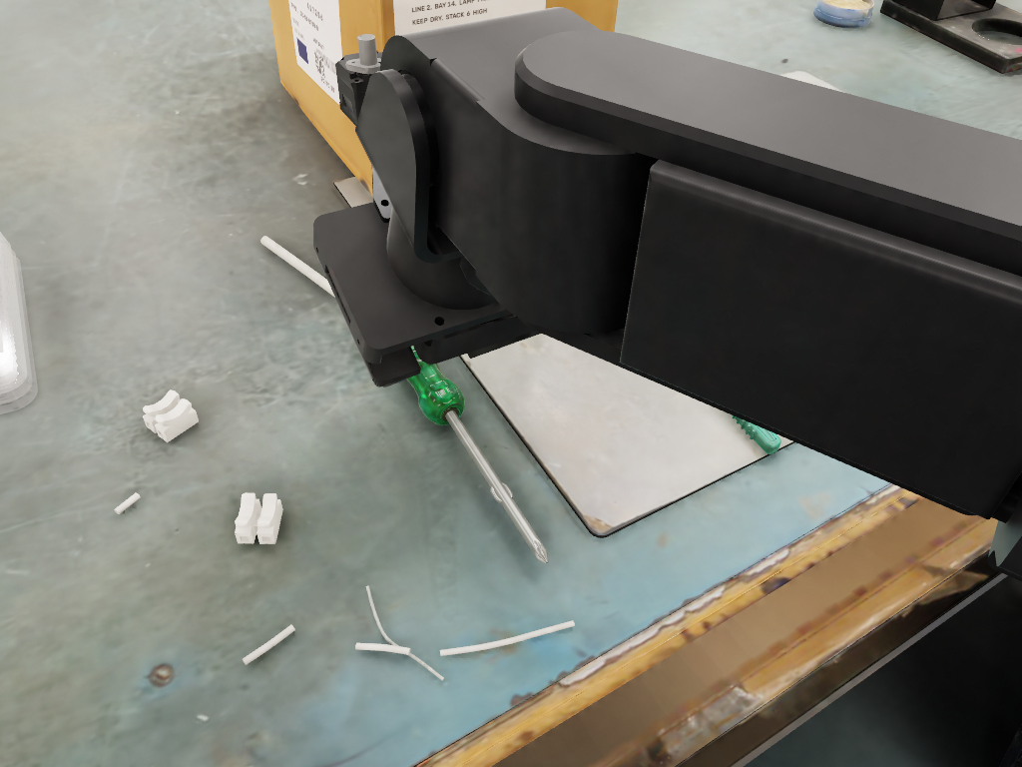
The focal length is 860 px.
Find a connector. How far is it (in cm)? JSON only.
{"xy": [159, 419], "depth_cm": 42.0}
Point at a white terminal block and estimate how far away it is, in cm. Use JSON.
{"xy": [272, 511], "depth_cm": 38.7}
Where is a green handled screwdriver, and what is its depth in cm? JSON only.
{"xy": [443, 392], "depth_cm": 43.4}
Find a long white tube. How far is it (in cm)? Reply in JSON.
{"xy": [296, 263], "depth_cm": 52.9}
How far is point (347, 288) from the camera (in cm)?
33.8
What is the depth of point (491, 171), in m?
0.234
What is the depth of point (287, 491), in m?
0.410
